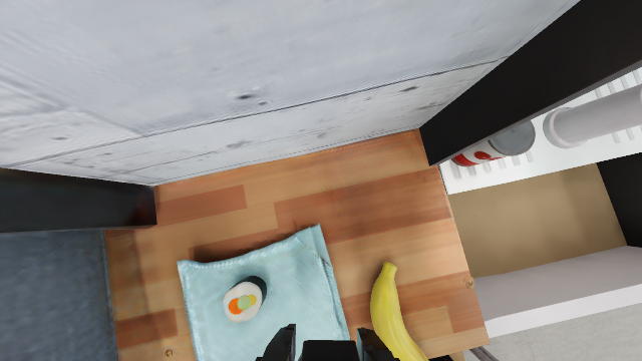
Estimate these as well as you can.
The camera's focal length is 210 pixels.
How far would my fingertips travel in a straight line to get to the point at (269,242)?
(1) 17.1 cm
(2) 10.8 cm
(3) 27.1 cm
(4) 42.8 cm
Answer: 2
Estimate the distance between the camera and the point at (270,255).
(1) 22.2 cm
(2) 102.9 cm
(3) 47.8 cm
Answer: 1
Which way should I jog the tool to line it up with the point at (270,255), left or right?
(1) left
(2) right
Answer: 1
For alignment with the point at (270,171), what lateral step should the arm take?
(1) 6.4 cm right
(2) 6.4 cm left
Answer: 2
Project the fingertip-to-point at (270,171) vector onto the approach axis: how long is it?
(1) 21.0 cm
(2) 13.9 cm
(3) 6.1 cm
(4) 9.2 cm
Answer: 3
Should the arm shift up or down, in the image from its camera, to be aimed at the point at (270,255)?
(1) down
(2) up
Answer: 2
